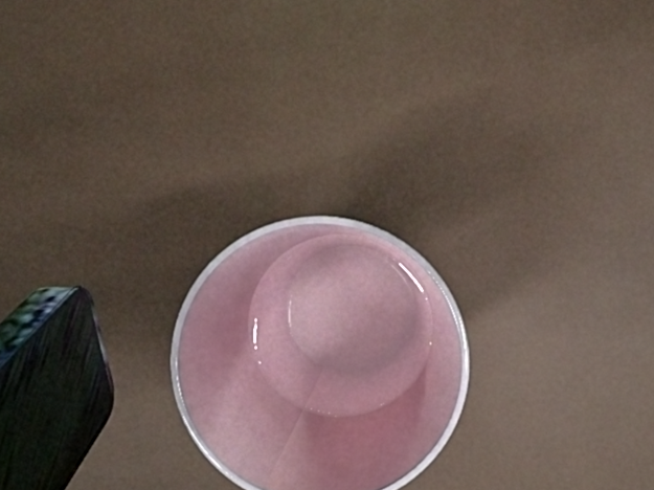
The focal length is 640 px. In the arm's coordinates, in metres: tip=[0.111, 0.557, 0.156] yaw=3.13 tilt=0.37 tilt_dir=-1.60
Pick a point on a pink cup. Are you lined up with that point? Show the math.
Pink cup: pixel (295, 410)
Going straight down, the gripper lands at: (404, 253)
Gap right in the image ≈ -0.036 m
Gap up in the image ≈ -0.054 m
Image right, in the arm's axes = (cos(yaw), sin(yaw)) = (cos(3.13), sin(3.13)) = (-1.000, 0.012)
Image up, in the arm's axes = (-sin(yaw), cos(yaw)) = (-0.012, -1.000)
Move = gap right × image right + gap up × image up = -0.036 × (-1.000, 0.012) + (-0.054) × (-0.012, -1.000) = (0.037, 0.054) m
New position = tip + move = (0.111, 0.557) + (0.037, 0.054) = (0.148, 0.611) m
Length of the move = √(0.037² + 0.054²) = 0.065 m
Lined up (within 0.02 m)? 0.065 ≥ 0.02, so no
